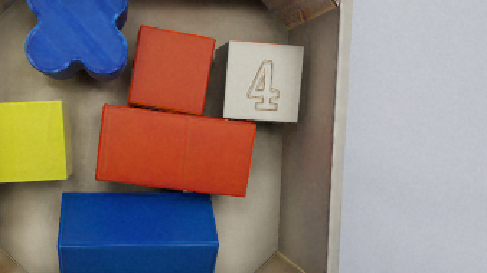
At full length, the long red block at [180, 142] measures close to 5.8 cm.
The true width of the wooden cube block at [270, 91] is 3.6 cm.
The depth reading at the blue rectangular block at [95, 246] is 20.6 cm.
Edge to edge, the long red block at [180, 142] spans 2.9 cm.
